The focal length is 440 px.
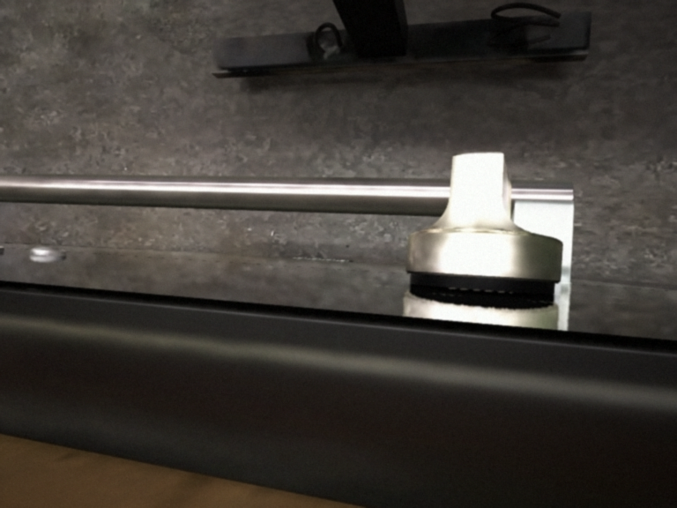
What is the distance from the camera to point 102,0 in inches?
38.17

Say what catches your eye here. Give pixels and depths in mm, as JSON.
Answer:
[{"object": "metal bar", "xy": [89, 186], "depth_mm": 250}, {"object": "oven knob", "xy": [485, 256], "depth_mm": 93}]

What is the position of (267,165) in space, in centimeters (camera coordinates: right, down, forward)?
(-13.8, -17.3, 86.1)

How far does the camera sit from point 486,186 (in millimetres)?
94

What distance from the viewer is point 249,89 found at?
34.43 inches

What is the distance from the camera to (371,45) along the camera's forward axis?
2.244 feet

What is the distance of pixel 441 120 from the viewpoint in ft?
2.56

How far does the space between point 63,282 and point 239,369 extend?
0.114ft

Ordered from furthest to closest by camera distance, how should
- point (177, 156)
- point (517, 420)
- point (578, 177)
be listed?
point (177, 156) → point (578, 177) → point (517, 420)

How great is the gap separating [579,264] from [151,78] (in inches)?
35.60

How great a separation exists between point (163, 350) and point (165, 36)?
3.417 feet

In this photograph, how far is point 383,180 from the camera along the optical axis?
0.693ft

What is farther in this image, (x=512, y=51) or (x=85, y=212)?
(x=85, y=212)

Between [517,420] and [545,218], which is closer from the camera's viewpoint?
[517,420]

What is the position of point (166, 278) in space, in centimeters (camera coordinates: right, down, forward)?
(-3.5, 0.5, 9.0)

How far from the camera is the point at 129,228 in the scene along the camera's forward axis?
0.94m

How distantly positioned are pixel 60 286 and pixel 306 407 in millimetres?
41

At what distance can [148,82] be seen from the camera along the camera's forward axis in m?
0.93
